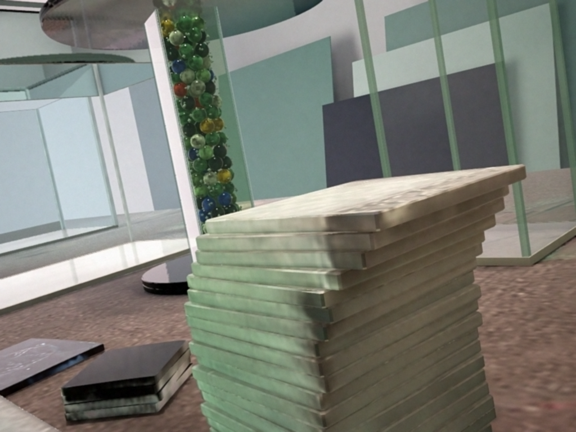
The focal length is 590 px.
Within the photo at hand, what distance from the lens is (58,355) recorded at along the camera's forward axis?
0.392m

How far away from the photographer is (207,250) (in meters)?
0.173

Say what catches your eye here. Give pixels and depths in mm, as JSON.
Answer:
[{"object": "single dark glass tile", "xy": [32, 354], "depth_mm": 406}]

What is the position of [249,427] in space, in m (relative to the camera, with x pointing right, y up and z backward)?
(-0.011, -0.062, -0.172)

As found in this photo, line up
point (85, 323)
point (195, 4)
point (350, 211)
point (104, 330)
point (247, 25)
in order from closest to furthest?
point (350, 211) → point (104, 330) → point (85, 323) → point (195, 4) → point (247, 25)

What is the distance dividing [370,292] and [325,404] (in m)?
0.029

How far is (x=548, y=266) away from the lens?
16.16 inches

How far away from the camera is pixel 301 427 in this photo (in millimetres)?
152

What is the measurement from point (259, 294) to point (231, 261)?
0.015 meters

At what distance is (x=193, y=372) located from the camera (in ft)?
0.635

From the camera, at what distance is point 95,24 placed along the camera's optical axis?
1.830ft

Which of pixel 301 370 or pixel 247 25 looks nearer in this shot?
pixel 301 370

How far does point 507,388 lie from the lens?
24.3cm

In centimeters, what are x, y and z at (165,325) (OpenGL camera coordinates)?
(-9.1, -8.1, -44.1)

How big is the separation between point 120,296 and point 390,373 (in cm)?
46.3

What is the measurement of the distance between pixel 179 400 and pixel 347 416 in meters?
0.165

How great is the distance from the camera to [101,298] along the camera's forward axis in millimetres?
584
